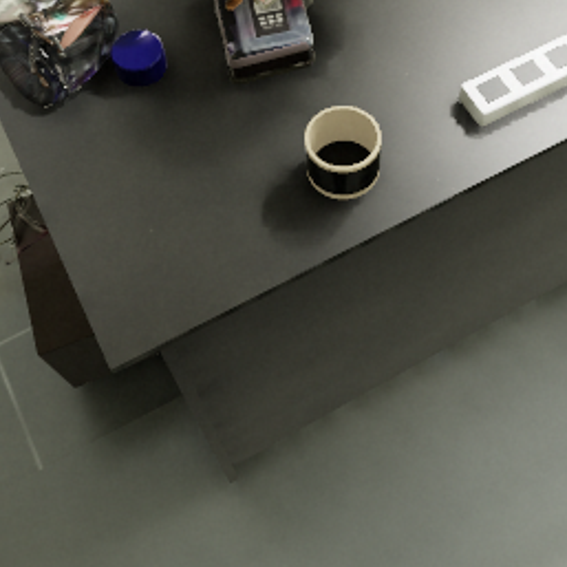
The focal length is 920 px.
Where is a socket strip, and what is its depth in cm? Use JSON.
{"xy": [523, 73], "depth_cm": 117.0}
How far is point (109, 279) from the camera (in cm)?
106.5
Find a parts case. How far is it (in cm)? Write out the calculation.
Position in the image: (281, 27)
Edge pixels: (218, 27), (306, 10)
Apparent span = √((306 - 218)² + (27 - 10)²) = 90 px
Physical span ≈ 11.6 cm
Depth = focal length · physical span / apparent span = 920 · 11.6 / 90 = 118.6 cm
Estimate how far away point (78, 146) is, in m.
1.157
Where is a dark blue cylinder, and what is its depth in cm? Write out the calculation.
Position in the image: (133, 56)
Edge pixels: (110, 58), (167, 58)
Apparent span = 167 - 110 = 57 px
Physical span ≈ 7.2 cm
Depth = focal length · physical span / apparent span = 920 · 7.2 / 57 = 116.2 cm
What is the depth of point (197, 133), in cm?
116.5
